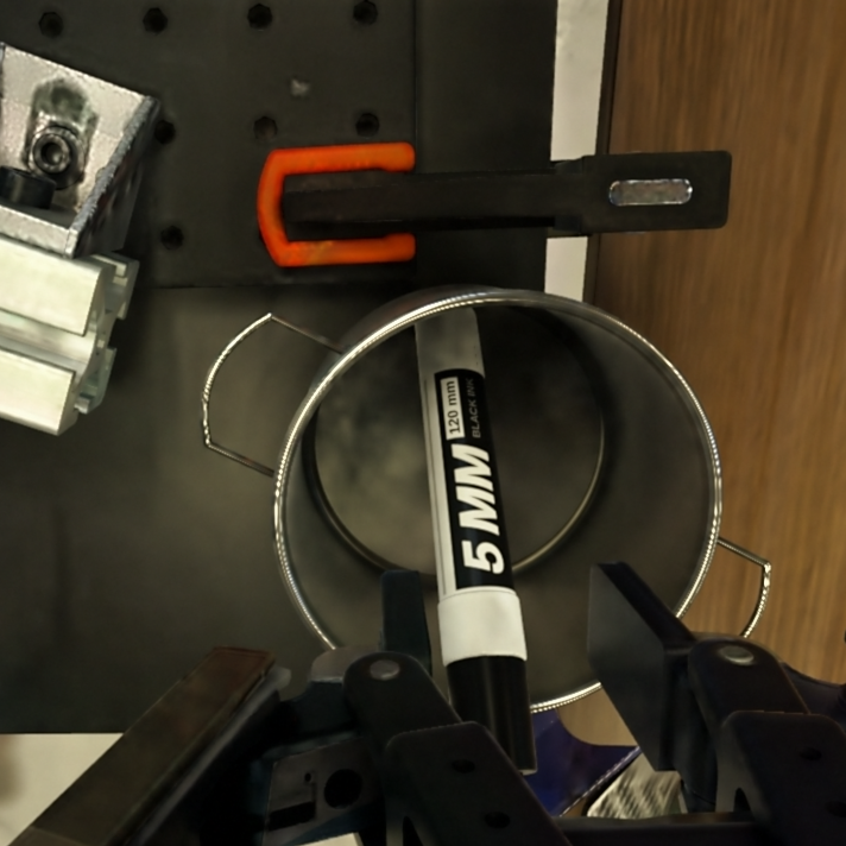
From the end effector fingertips to point (687, 463) it is 6 cm.
Depth aside, aligning with point (307, 37) needs a move of 4 cm to the left and 12 cm up.
Looking down the gripper's axis, the fingertips are behind point (307, 37) by 7 cm.
